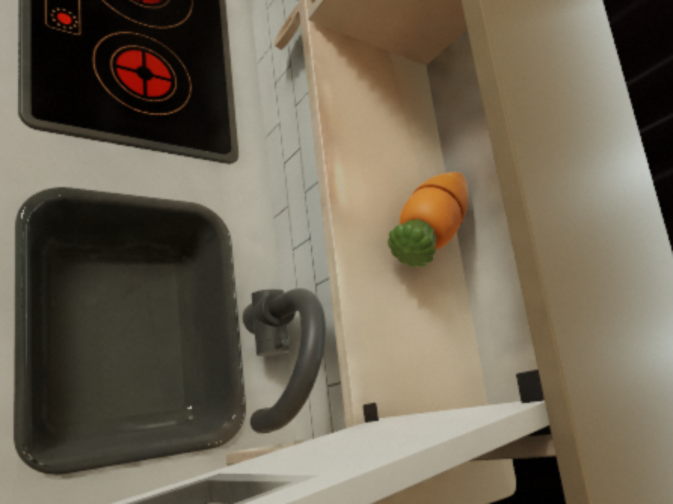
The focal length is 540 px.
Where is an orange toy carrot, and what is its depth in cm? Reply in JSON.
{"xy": [457, 187], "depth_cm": 34.9}
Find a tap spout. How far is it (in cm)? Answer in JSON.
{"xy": [302, 376], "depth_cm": 42.5}
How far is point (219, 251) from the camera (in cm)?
55.5
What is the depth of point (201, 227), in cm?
55.7
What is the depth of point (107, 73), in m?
0.526
